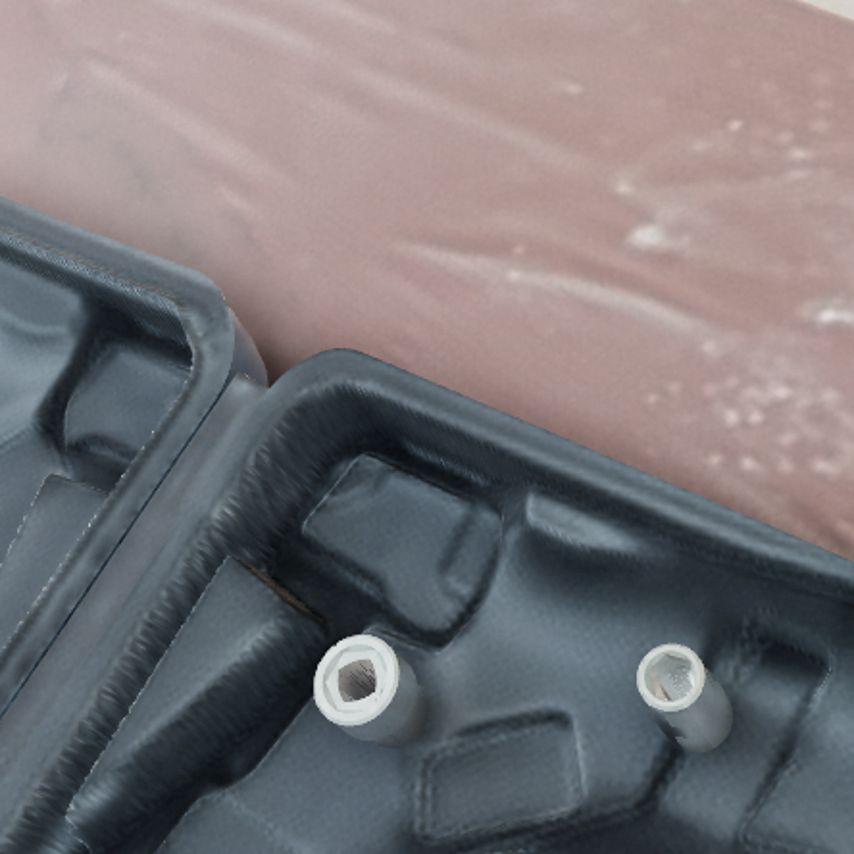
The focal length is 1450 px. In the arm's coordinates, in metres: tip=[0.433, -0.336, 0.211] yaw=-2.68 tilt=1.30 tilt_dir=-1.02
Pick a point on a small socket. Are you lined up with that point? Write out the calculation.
Small socket: pixel (693, 708)
Where the gripper would land if it went straight down: below the picture
Offset right in the picture ≈ 0.007 m
Offset up in the picture ≈ 0.022 m
Picture right, in the arm's axes = (cos(yaw), sin(yaw)) = (cos(-2.68), sin(-2.68)) = (-0.895, -0.445)
Picture up, in the arm's axes = (-sin(yaw), cos(yaw)) = (0.445, -0.895)
Move = offset right * picture right + offset up * picture up = 0.007 * (-0.895, -0.445) + 0.022 * (0.445, -0.895) = (0.004, -0.023) m
Target = tip + move = (0.433, -0.336) + (0.004, -0.023) = (0.437, -0.359) m
Length of the move = sqrt(0.004^2 + (-0.023)^2) = 0.023 m
Lined up (within 0.02 m)? 0.023 >= 0.02, so no
